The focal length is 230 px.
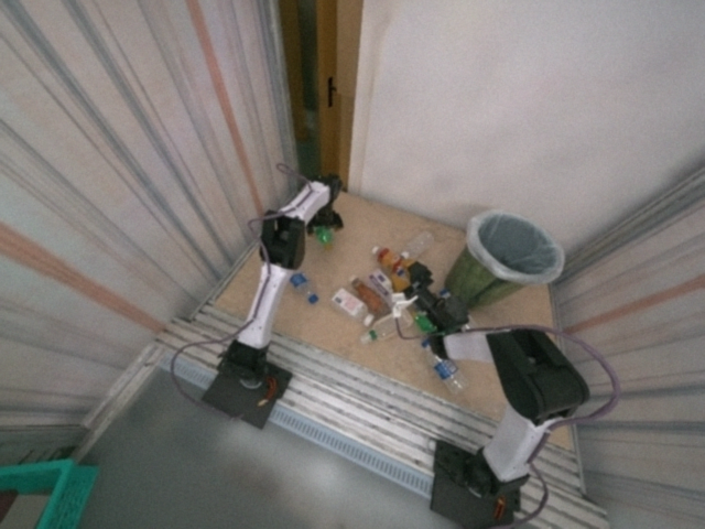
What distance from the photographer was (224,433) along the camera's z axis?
577 mm

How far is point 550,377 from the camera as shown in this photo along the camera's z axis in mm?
343

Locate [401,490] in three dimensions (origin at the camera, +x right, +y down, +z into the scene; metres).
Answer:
(0.114, 0.528, 0.546)

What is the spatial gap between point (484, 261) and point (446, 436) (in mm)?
476

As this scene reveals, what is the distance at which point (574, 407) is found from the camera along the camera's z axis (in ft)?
1.124

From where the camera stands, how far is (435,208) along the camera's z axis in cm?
101.4

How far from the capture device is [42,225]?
0.396 metres

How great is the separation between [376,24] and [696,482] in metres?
1.250

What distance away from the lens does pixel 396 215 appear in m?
1.060

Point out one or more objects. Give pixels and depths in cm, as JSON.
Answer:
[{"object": "clear plastic bottle", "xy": [387, 331], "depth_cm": 70.4}, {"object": "container", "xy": [530, 245], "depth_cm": 71.8}, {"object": "brown plastic bottle", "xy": [373, 298], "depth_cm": 75.1}]

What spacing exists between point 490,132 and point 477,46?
0.740 feet

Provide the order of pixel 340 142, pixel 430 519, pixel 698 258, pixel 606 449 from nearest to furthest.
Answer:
pixel 430 519 → pixel 698 258 → pixel 606 449 → pixel 340 142

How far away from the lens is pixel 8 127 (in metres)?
0.331

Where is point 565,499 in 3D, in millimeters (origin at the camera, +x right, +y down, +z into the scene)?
(517, 570, 568)

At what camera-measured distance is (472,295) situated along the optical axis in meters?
0.747

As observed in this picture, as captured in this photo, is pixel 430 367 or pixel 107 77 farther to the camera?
pixel 430 367

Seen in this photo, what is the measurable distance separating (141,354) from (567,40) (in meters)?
1.346

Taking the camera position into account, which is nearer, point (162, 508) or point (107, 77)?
point (107, 77)
